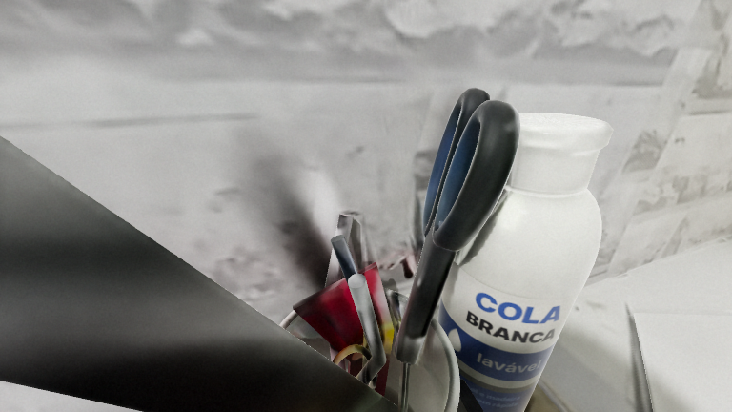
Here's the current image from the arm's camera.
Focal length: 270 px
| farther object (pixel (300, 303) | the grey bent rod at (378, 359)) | Pixel (300, 303) |
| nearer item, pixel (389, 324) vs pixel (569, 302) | Pixel (569, 302) |
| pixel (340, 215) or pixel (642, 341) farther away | Pixel (642, 341) |
